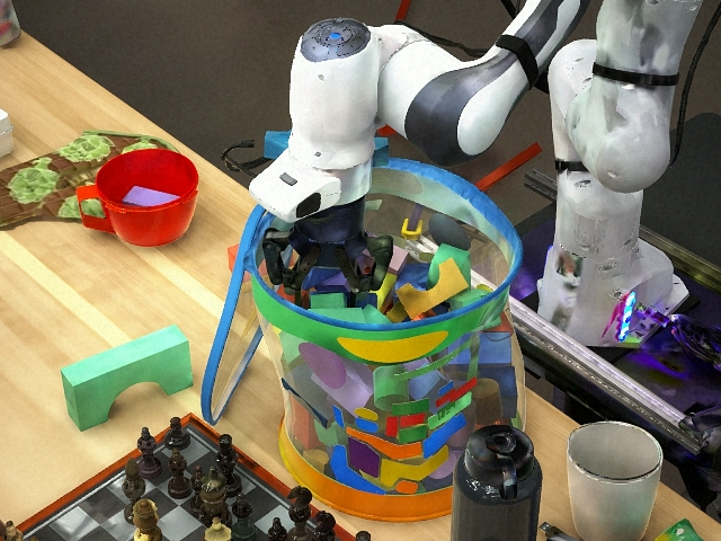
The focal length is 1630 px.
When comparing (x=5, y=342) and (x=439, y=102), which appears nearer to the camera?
(x=439, y=102)

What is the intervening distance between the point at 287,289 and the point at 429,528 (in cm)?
31.0

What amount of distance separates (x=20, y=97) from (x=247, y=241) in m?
0.869

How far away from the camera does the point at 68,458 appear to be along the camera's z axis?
189.6cm

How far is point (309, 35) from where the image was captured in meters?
1.595

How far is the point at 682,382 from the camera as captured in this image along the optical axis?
7.105ft

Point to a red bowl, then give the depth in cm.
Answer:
[175,216], 216.5 cm

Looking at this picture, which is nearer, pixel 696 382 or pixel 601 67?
pixel 601 67

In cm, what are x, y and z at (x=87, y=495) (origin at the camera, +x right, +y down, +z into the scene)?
(-30.6, 25.1, 182.3)

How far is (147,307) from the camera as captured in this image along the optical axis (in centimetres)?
210.6

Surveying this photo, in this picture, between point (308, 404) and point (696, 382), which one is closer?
point (308, 404)

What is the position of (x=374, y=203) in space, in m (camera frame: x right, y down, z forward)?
(0.017, -0.079, 1.914)

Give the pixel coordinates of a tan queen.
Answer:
[142,513]

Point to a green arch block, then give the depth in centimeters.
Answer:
(148, 361), 192.6 centimeters

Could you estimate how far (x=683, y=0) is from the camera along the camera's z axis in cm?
190.3

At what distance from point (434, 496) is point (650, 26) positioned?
0.610 m

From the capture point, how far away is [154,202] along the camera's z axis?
2.214 m

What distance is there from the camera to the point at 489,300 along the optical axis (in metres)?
1.664

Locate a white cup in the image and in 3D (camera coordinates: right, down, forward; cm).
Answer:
(628, 468), at (29.5, 21.8, 179.4)

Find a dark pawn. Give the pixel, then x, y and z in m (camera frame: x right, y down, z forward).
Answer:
(145, 466), at (-0.242, 0.221, 1.838)

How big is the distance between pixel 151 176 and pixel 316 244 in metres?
0.593

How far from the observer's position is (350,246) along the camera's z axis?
5.681 ft
